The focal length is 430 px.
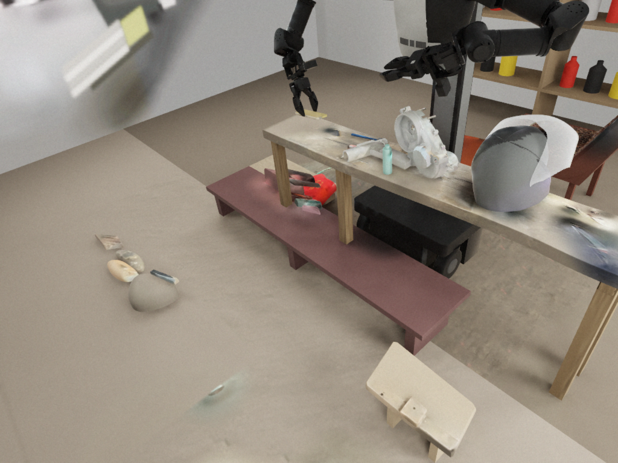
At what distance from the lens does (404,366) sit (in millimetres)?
1565

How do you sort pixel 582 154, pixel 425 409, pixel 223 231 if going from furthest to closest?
pixel 223 231 > pixel 582 154 > pixel 425 409

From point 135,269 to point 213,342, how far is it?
75.3cm

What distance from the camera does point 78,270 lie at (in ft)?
8.144

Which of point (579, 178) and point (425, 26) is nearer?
point (425, 26)

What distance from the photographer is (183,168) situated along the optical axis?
3333 millimetres

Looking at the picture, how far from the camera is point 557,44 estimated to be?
1293mm

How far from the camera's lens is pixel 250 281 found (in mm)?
2289

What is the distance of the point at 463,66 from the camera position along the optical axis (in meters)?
1.806

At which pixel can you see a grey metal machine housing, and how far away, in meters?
(424, 146), 1.601 meters

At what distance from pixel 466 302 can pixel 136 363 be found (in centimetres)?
154.8

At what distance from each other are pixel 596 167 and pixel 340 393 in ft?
5.377

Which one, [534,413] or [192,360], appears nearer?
[534,413]

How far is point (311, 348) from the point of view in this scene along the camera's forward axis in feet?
6.300

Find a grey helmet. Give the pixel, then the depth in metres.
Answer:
[518, 179], 1.368 metres

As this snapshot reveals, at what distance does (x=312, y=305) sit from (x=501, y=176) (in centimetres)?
109.1

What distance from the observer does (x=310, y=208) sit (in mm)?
2373

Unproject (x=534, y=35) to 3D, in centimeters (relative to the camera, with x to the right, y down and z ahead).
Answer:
(65.2, -56.7, 124.6)

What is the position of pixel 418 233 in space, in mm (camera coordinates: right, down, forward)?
(514, 7, 2024)
